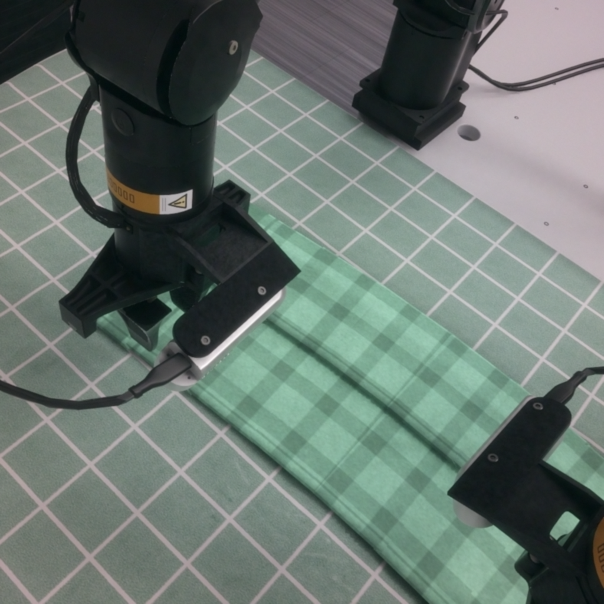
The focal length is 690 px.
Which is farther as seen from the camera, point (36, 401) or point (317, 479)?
point (317, 479)

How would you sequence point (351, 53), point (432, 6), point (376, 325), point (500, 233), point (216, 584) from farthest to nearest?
point (351, 53) → point (500, 233) → point (432, 6) → point (376, 325) → point (216, 584)

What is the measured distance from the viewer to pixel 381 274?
1.960ft

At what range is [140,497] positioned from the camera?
0.458m

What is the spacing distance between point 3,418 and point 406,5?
482mm

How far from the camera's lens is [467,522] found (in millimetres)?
343

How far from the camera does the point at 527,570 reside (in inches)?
13.36

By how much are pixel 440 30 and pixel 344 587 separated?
0.468 metres

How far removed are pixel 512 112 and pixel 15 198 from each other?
52.4 cm

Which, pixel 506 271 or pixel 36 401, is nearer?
pixel 36 401

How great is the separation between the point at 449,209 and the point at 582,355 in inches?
7.13

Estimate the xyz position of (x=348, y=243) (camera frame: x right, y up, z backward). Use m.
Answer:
(0.041, 0.052, -0.613)

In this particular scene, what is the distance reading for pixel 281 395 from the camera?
510mm

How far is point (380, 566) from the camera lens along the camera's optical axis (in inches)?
17.88

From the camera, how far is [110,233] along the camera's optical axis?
580 mm

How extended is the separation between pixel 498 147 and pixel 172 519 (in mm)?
503

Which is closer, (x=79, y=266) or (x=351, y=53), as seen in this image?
(x=79, y=266)

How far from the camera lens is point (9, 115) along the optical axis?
64.2 centimetres

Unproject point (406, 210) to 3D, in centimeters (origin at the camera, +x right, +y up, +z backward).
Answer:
(9.8, 8.6, -64.4)

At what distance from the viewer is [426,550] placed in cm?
45.8

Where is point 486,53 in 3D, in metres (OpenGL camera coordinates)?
(0.221, 0.296, -0.819)

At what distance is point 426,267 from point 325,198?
11.5cm

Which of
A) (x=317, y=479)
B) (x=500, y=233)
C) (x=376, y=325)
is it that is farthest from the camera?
(x=500, y=233)
